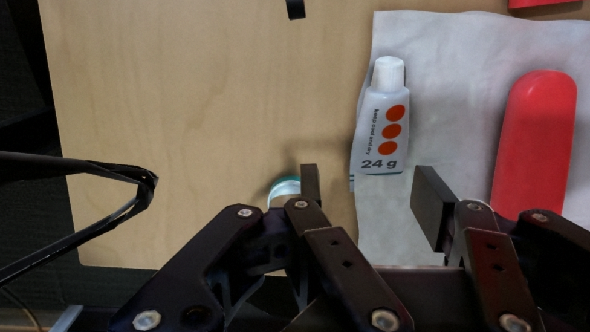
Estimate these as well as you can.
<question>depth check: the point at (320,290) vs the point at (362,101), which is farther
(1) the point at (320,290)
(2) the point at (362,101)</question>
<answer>(2)</answer>
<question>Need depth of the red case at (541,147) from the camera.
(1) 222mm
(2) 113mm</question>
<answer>(1)</answer>
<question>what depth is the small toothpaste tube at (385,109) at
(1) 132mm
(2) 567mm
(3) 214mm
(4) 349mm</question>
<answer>(3)</answer>
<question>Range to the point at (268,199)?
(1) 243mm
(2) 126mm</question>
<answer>(1)</answer>
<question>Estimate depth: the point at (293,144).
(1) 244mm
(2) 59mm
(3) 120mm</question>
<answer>(1)</answer>
